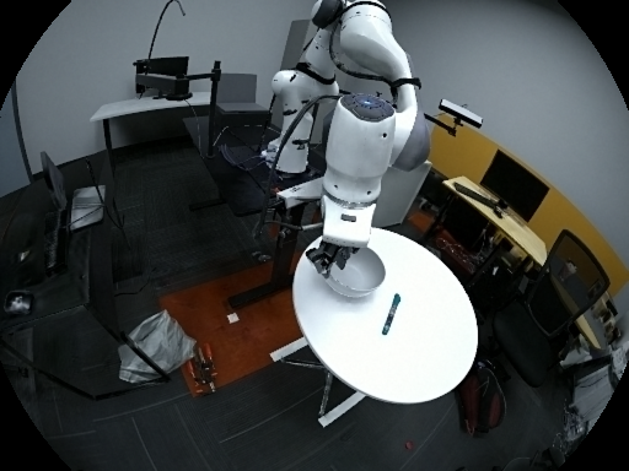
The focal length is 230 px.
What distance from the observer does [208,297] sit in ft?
4.012

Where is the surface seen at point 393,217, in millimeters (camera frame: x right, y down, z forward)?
(768, -173, 2167)

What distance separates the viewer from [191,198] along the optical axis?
184.1 cm

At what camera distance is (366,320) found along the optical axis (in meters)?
0.528

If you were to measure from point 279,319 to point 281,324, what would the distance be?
3.3 centimetres

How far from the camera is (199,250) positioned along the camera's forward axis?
1455mm

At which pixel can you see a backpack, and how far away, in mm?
(488, 415), 777 mm

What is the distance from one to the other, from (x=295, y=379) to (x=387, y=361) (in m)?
0.749

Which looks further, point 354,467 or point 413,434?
point 413,434

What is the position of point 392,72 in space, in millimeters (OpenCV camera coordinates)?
(147, -306, 347)

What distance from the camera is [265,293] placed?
4.268 feet

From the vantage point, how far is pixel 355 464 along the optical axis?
2.306 ft

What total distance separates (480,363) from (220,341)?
1.473 metres

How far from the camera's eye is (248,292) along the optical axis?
4.177 feet

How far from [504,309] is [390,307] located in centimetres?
103.2

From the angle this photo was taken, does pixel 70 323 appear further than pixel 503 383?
No

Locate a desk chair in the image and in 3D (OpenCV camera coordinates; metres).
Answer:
[546,308], at (1.468, 0.464, 0.900)

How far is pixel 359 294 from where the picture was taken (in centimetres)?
53.0

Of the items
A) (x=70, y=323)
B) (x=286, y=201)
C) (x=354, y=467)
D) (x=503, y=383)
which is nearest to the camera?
(x=286, y=201)
